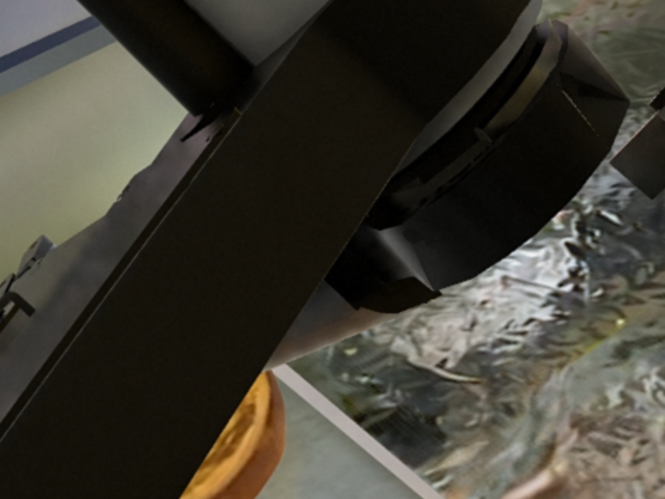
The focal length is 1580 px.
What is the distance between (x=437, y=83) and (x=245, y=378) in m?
0.067

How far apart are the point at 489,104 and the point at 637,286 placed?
1.280 feet

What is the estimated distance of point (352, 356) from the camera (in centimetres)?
67.6

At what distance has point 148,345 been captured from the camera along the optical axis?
0.243 metres

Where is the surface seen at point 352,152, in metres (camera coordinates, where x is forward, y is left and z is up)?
(0.273, -0.003, 0.017)

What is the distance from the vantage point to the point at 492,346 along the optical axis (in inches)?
26.01

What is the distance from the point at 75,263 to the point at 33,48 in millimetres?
252

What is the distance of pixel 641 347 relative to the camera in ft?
2.101

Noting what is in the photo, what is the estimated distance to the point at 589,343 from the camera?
0.649 metres

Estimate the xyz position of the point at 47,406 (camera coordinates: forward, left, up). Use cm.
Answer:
(23.0, 4.2, -2.3)

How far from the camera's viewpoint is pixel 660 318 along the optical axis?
652 mm

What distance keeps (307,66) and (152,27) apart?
0.028 meters

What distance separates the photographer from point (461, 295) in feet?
2.265

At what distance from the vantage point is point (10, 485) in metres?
0.223

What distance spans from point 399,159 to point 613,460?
1.131 ft

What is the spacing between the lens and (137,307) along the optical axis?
0.243 m

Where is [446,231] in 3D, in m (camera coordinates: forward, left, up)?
(0.299, -0.021, 0.003)
